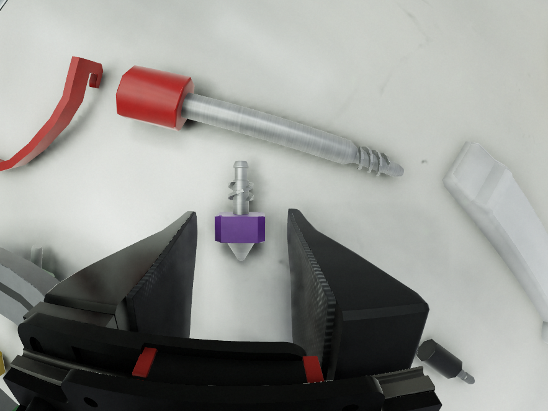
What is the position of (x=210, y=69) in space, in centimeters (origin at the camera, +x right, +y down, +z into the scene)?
(-3.1, -6.7, 13.5)

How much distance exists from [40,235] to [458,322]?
0.849 feet

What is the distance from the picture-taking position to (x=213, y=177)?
0.456 feet

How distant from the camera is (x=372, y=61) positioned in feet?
0.455

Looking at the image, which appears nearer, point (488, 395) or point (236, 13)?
point (236, 13)

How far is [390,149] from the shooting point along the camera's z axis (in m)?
0.142

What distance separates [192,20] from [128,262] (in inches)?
5.06

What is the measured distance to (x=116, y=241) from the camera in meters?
0.139

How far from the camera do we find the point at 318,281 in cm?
6.8

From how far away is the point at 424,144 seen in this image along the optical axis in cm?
14.3

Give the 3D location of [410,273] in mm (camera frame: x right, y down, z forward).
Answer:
(74, 37, 148)

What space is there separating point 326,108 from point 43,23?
0.189m

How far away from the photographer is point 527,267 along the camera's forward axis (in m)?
0.135

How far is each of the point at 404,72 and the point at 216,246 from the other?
13.5cm

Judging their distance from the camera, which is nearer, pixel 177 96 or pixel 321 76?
pixel 177 96

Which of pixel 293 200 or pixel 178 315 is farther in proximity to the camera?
pixel 293 200

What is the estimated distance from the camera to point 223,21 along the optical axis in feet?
0.438
